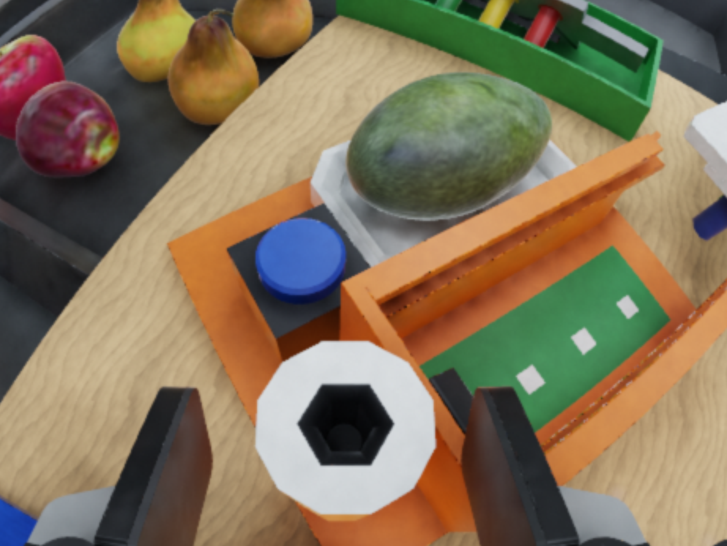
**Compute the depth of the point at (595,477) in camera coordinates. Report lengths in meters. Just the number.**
0.164

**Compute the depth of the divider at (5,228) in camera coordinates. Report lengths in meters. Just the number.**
0.261

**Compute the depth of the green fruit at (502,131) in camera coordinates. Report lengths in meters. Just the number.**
0.172

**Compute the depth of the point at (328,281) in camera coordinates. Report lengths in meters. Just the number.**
0.154

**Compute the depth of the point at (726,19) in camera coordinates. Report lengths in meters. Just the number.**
0.517

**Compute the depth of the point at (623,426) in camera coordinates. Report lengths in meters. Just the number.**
0.112

